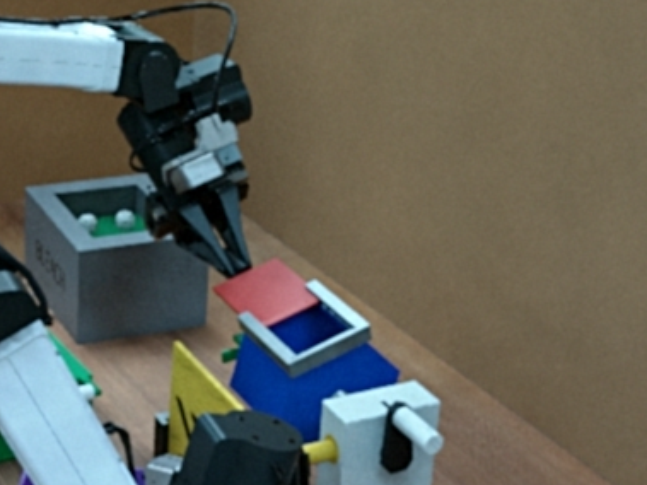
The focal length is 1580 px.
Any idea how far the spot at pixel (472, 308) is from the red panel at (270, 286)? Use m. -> 0.34 meters
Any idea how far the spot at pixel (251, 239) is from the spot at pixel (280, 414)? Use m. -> 0.71 meters
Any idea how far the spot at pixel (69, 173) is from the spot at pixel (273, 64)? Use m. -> 0.35 meters
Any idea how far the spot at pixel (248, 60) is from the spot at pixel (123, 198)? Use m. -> 0.29 meters
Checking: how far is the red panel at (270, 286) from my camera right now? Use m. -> 1.46 meters
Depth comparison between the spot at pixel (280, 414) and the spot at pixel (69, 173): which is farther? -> The spot at pixel (69, 173)
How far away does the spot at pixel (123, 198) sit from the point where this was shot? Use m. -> 1.89 meters
